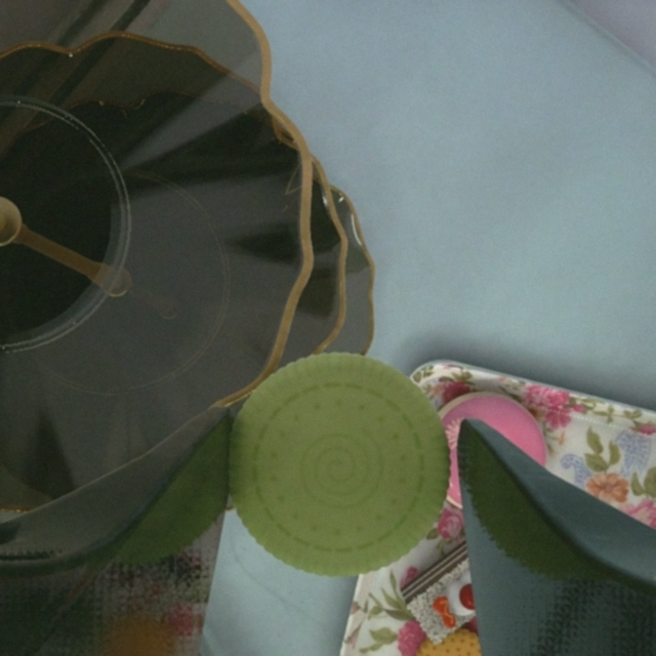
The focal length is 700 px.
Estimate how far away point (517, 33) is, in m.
0.45
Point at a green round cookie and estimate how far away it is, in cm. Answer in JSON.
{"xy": [329, 455], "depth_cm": 14.4}
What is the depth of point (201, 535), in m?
0.12
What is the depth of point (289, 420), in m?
0.14
